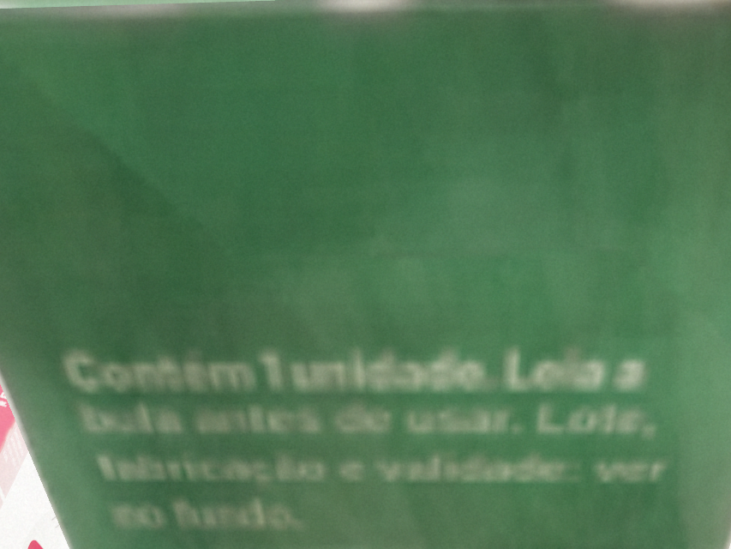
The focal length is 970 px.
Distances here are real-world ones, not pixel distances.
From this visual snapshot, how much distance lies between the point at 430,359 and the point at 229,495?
1.2cm

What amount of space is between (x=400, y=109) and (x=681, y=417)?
18 mm

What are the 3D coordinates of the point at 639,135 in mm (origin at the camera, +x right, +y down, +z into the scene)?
(8, -4, 30)

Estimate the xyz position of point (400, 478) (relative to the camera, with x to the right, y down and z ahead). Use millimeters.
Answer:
(2, 9, 42)

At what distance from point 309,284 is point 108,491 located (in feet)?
0.051

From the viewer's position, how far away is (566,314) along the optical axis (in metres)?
0.035

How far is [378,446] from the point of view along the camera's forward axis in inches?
1.58

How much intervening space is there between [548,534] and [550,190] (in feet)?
0.063

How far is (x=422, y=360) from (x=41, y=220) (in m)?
0.015

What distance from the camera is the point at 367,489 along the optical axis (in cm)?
4.2

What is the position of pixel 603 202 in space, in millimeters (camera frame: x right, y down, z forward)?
(8, -2, 32)

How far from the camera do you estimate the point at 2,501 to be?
407 mm

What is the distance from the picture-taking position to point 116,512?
0.044 metres

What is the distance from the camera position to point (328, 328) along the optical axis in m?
0.036

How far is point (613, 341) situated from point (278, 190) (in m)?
0.014

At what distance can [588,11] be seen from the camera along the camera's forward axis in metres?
0.027

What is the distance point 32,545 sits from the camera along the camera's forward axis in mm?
403

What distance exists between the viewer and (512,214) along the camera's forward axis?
0.106 feet
